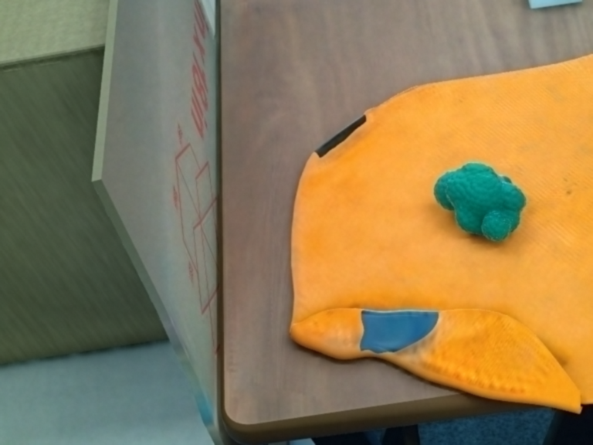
From the viewpoint of this photo, the spot at 302,368 is 75 cm away.
The image puts the green broccoli @ 476,191 at a depth of 78 cm.
Out of the spot at 530,5 and the spot at 343,324, closest to the camera is the spot at 343,324.
The distance from the camera to the spot at 421,114 is 90 cm.
Measured in 3D, the distance from the green broccoli @ 476,191 to the spot at 14,201 is 29 cm.
